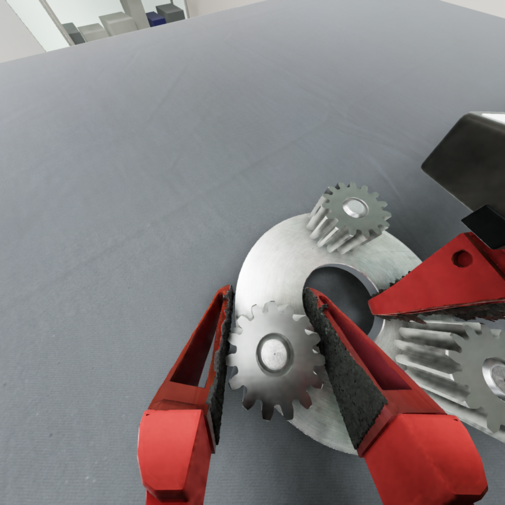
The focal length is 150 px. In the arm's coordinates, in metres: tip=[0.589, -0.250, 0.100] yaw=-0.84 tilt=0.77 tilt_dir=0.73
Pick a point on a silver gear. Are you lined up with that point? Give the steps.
Silver gear: pixel (333, 231)
Going straight down, the gripper lands at: (267, 295)
Gap right in the picture ~ 0.036 m
Gap up in the picture ~ 0.034 m
Picture right, in the arm's axes = (cos(yaw), sin(yaw)) = (cos(-0.84), sin(-0.84)) = (0.667, -0.745)
Picture up, in the arm's axes = (-sin(yaw), cos(yaw)) = (0.745, 0.667)
Move = gap right * picture right + gap up * picture up = 0.036 * (0.667, -0.745) + 0.034 * (0.745, 0.667) = (0.049, -0.004) m
New position = tip + move = (0.589, -0.250) + (0.049, -0.004) = (0.638, -0.254) m
Length of the move = sqrt(0.049**2 + (-0.004)**2) = 0.049 m
Lined up (within 0.02 m)? 0.049 >= 0.02, so no
